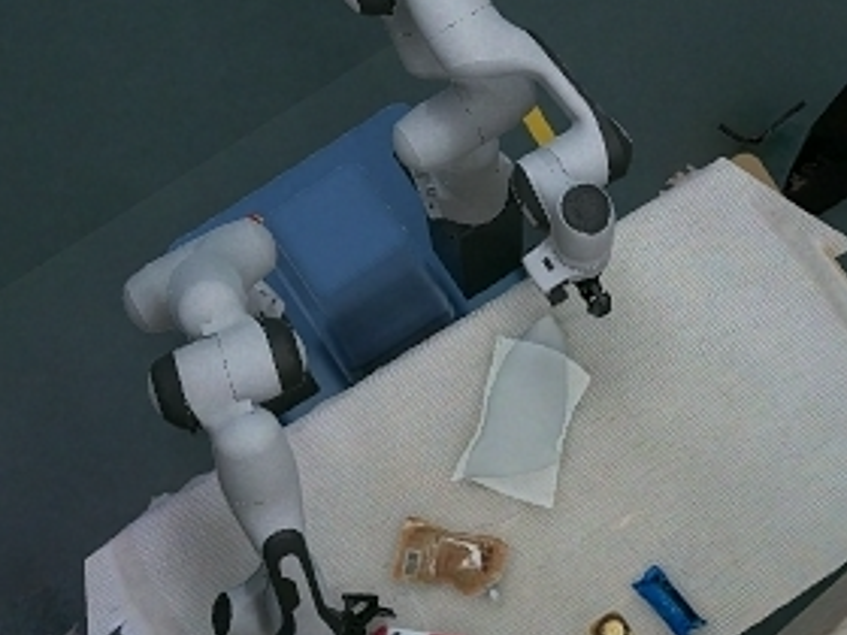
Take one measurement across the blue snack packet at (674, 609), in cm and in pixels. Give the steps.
True span ≈ 11.4 cm
Endpoints: (644, 575), (691, 628)
Apparent span = √((691 − 644)² + (628 − 575)²) = 71 px
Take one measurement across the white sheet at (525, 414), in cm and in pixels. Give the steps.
True span ≈ 26.3 cm
Endpoints: (502, 492), (545, 348)
Apparent span = √((545 − 502)² + (492 − 348)²) = 150 px
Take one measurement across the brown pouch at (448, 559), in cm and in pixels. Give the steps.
True span ≈ 17.8 cm
Endpoints: (399, 547), (501, 572)
Apparent span = √((501 − 399)² + (572 − 547)²) = 105 px
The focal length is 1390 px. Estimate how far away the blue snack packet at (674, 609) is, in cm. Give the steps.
Distance = focal length × true span / apparent span = 1390 × 11.4 / 71 = 223.2 cm
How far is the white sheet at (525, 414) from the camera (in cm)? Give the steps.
Distance = focal length × true span / apparent span = 1390 × 26.3 / 150 = 243.7 cm
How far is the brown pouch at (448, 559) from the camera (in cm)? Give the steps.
Distance = focal length × true span / apparent span = 1390 × 17.8 / 105 = 235.6 cm
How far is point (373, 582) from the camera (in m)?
2.371
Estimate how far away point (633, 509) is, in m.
2.391
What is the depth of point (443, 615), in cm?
234.7
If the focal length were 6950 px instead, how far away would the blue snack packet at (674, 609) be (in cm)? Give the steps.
Distance = focal length × true span / apparent span = 6950 × 11.4 / 71 = 1115.9 cm
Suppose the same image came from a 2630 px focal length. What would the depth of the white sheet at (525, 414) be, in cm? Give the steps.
Distance = focal length × true span / apparent span = 2630 × 26.3 / 150 = 461.1 cm
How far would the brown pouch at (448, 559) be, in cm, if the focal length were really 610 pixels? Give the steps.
Distance = focal length × true span / apparent span = 610 × 17.8 / 105 = 103.4 cm
